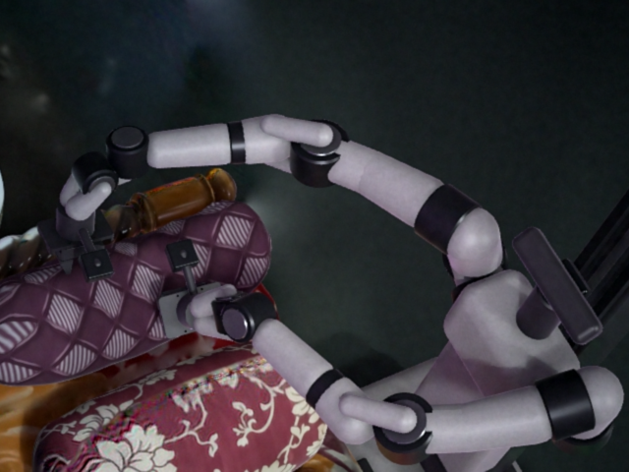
Question: Looking at this photo, is the spot at x=151, y=430 farther from the camera than the spot at x=444, y=80? Yes or no?
Answer: No

Question: Compare the spot at x=471, y=445 with the spot at x=364, y=303: which one is closer to the camera?
Answer: spot at x=471, y=445

Question: Checking: how far is the spot at x=364, y=303 from the spot at x=428, y=319? [centimeters] Number only.
Answer: 14

